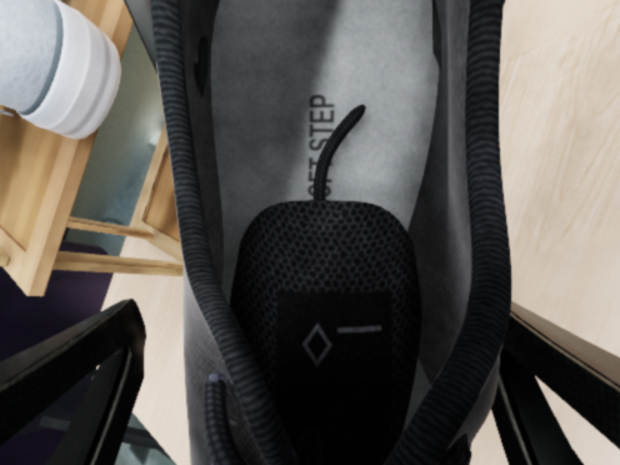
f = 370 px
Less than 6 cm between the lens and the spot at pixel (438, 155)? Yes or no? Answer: No
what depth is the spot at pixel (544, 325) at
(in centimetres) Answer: 8.0
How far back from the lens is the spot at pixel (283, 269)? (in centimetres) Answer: 9.1
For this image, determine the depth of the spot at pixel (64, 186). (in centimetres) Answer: 21.6
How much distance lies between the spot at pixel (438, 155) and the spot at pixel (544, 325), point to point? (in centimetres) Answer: 4.9
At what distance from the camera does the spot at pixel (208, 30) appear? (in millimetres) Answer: 111
